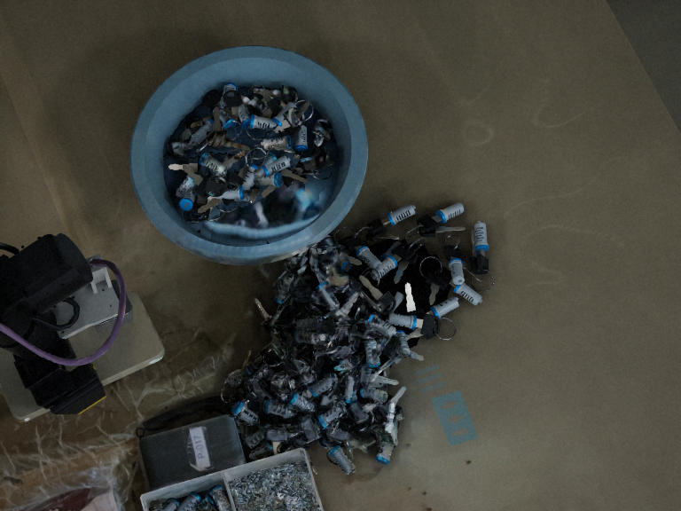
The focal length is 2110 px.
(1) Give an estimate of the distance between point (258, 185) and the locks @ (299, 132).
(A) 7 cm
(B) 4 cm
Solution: (A) 7 cm
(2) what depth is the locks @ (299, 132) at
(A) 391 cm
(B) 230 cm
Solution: (B) 230 cm
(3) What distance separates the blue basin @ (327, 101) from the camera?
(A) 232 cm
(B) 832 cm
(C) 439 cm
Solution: (A) 232 cm
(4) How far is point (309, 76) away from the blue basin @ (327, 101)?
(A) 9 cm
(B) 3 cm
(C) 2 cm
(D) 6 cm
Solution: (B) 3 cm
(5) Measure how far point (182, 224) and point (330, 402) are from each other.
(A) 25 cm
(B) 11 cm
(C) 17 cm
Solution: (A) 25 cm
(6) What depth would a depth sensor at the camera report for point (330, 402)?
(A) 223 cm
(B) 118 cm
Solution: (A) 223 cm
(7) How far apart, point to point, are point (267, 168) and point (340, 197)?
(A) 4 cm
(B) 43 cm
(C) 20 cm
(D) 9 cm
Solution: (D) 9 cm
